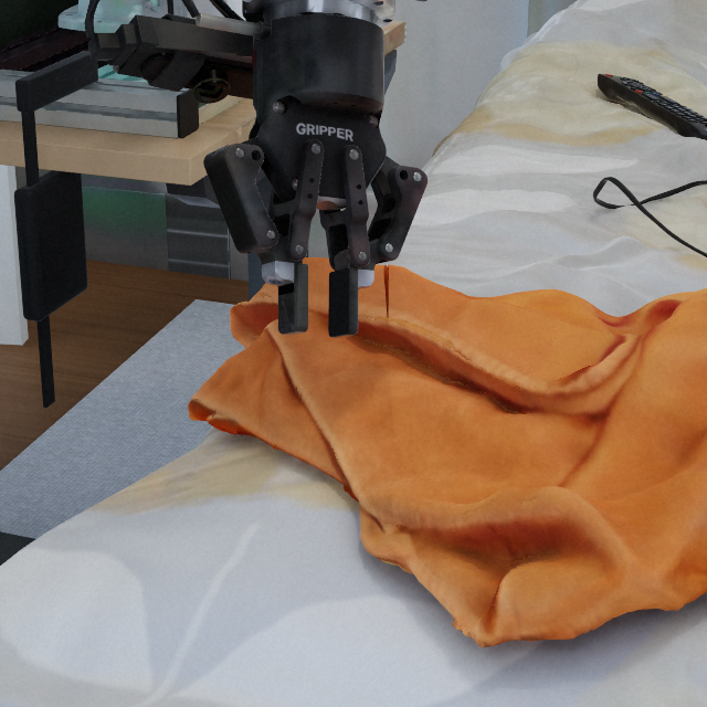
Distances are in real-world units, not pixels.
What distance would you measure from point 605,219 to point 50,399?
0.536 m

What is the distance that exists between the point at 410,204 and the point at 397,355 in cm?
11.4

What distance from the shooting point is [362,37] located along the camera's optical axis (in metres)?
0.956

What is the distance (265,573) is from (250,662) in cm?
5.9

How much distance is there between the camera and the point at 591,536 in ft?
2.779

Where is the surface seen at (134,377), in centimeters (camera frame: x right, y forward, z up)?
(-36.0, 282.9, -3.9)

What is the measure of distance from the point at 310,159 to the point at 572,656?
30.5 cm

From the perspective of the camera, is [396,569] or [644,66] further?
[644,66]

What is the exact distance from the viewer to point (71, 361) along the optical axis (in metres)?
2.903

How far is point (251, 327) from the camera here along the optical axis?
118.3 centimetres

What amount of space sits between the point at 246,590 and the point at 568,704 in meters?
0.182

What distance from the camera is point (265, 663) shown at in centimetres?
87.0

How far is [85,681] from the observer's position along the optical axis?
88.0 cm

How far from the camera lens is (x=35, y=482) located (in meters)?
2.472

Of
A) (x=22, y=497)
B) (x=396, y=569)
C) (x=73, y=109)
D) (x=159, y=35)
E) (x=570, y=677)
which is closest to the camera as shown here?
(x=570, y=677)

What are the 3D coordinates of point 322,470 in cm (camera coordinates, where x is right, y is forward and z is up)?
(-1.8, 99.4, -6.7)

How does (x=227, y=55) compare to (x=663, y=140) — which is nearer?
(x=227, y=55)

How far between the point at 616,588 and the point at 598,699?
54 millimetres

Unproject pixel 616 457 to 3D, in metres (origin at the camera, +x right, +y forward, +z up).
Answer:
(0.147, 0.961, -0.058)

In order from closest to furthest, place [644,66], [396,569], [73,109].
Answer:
[396,569]
[73,109]
[644,66]

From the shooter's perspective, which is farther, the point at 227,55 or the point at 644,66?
the point at 644,66

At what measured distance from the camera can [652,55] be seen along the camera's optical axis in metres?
1.973

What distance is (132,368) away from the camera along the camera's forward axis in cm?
286.3
